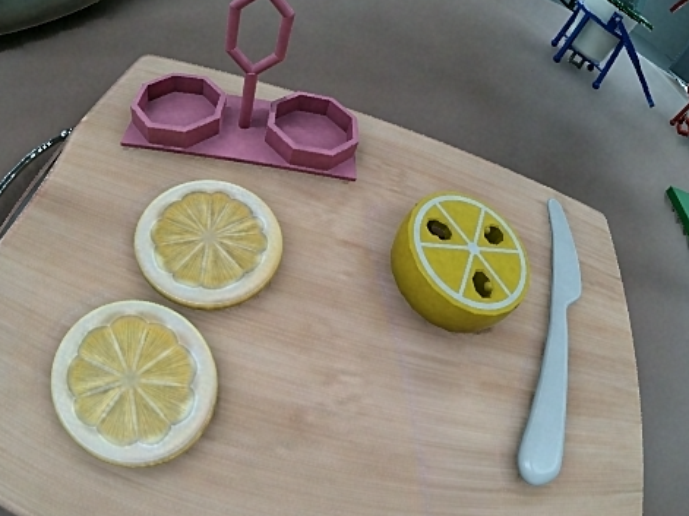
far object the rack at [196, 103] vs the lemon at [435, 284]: The rack
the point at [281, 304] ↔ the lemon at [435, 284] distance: 2.3 in
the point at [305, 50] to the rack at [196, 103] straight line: 5.1 in
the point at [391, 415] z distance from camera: 5.7 in
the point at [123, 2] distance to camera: 10.6 in
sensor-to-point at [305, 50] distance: 11.3 in
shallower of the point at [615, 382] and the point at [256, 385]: The point at [256, 385]
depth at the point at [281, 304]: 6.1 in
